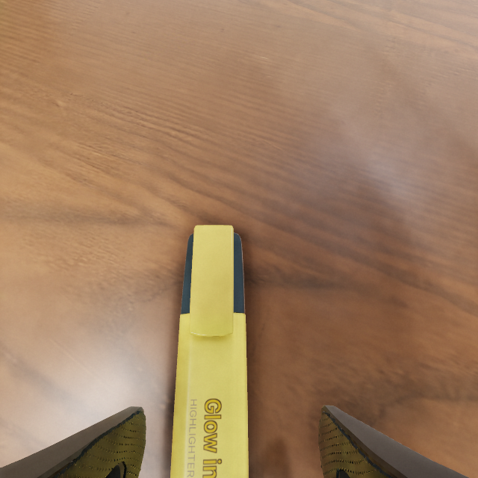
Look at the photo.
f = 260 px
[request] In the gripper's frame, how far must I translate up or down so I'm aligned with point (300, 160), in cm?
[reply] Go 9.3cm up.
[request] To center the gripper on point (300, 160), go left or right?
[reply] Confirmed: right.
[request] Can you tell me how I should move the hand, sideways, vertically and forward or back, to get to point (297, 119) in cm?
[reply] Should be 3.5cm right, 12.0cm up and 7.6cm forward.
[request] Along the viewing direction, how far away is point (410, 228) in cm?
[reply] The camera is 12.1cm from point (410, 228).
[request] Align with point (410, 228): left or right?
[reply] Right!
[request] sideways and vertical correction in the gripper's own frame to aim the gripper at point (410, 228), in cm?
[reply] Move the gripper 8.2cm right and 5.7cm up.
